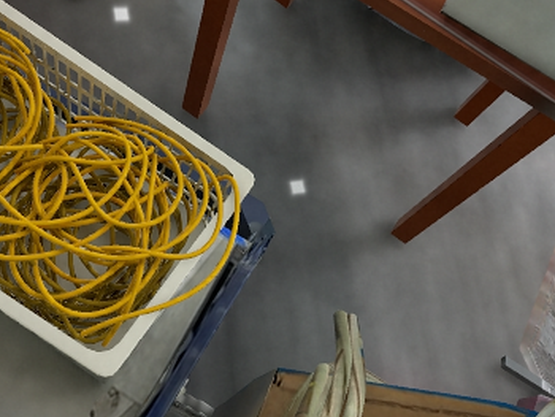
As the crow flies, the gray metal rail at pixel (512, 367) to the surface at (30, 405) is 80 cm.
The yellow cable coil at pixel (137, 257) appears at a camera distance of 63 cm.
The estimated distance from the yellow cable coil at pixel (137, 257) to the surface at (111, 290) is 11 cm.
